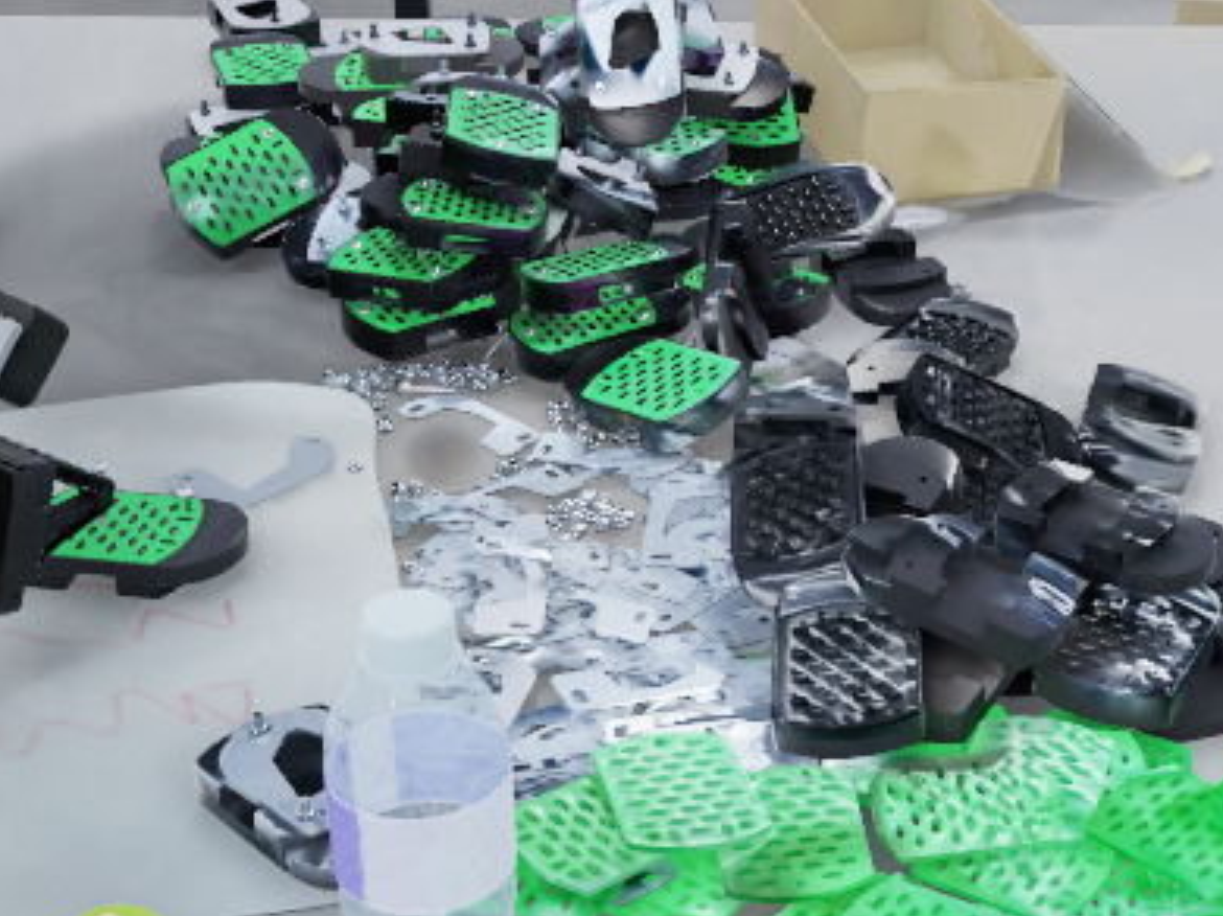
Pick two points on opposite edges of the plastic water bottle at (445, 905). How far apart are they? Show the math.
Real size ≈ 5.7 cm
Edge pixels: (341, 913), (513, 900)
Size in pixels = √((513 - 341)² + (913 - 900)²) = 172 px
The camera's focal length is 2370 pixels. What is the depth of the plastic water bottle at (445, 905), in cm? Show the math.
Distance = focal length · real size / size in pixels = 2370 · 5.7 / 172 = 78.5 cm
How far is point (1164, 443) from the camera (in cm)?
127.4
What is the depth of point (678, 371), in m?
1.291
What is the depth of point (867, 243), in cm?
148.7
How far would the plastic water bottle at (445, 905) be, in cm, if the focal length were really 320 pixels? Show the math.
Distance = focal length · real size / size in pixels = 320 · 5.7 / 172 = 10.6 cm
